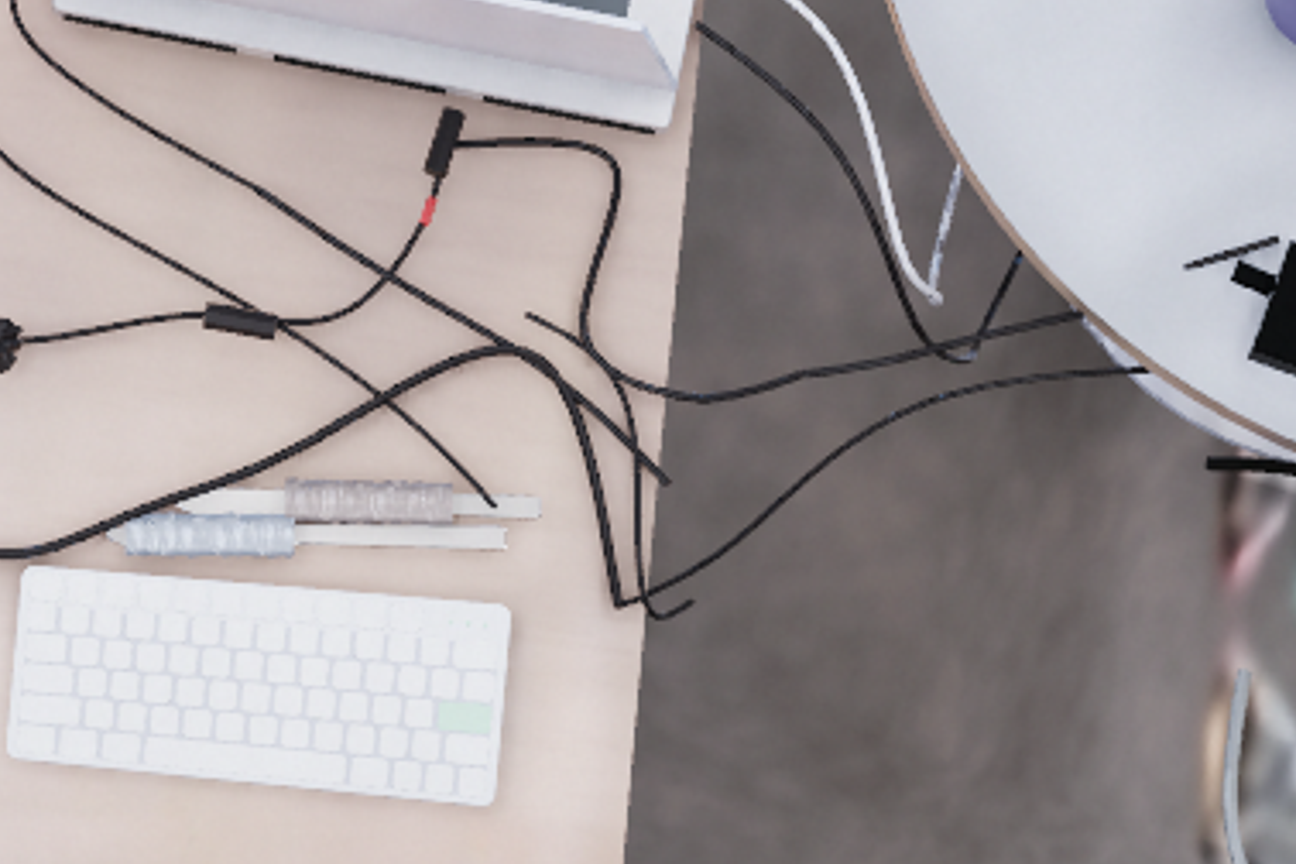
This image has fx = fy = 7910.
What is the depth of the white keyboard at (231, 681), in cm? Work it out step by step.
Physical span ≈ 27.7 cm
Endpoints: (14, 662), (503, 706)
Span in pixels = √((503 − 14)² + (706 − 662)²) = 491 px
Depth = focal length × physical span / span in pixels = 7910 × 27.7 / 491 = 446.2 cm
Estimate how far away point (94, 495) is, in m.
4.497
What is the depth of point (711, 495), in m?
5.282
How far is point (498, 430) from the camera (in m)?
4.519
